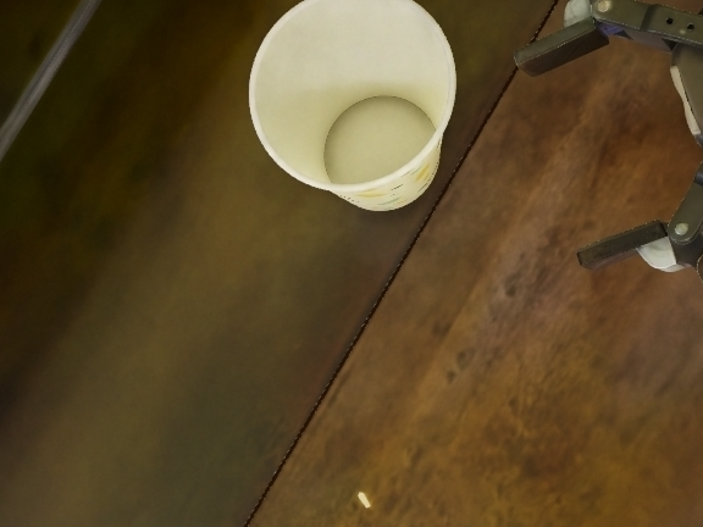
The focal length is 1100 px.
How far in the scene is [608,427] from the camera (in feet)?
1.806

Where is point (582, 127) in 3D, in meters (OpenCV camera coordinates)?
(0.119, -0.070, 0.566)

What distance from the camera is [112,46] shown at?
0.607 meters

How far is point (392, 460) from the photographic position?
0.552 m

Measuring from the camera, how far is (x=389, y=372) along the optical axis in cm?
55.7

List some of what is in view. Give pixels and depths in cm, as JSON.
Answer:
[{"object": "coffee cup", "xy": [314, 86], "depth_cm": 53.0}]

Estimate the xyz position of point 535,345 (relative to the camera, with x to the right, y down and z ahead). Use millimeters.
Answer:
(93, 42, 556)

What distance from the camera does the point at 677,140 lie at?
0.564 metres

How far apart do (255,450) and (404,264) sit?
0.397 ft

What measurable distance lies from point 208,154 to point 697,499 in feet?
1.007

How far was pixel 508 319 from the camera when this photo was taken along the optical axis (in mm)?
558

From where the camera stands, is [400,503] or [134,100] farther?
[134,100]

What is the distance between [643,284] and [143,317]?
258 mm

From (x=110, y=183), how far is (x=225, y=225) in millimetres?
68

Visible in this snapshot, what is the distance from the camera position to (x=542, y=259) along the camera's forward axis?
560 mm

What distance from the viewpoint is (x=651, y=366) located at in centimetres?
55.3
